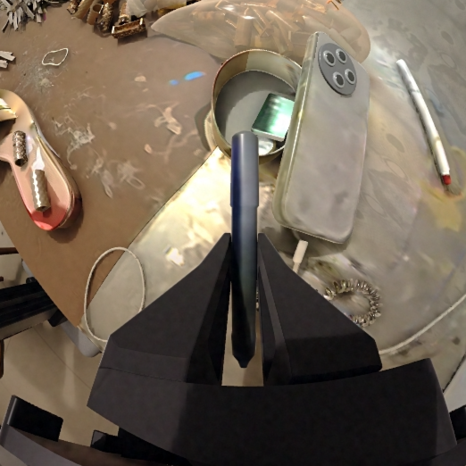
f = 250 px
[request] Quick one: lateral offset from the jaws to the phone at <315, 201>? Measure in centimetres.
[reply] 4.5 cm to the right
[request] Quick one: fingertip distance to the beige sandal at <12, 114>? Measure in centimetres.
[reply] 29.1 cm
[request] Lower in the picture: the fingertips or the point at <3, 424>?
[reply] the point at <3, 424>
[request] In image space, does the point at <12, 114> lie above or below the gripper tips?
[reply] above
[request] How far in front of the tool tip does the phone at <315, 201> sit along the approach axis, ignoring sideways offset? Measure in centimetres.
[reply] 4.6 cm
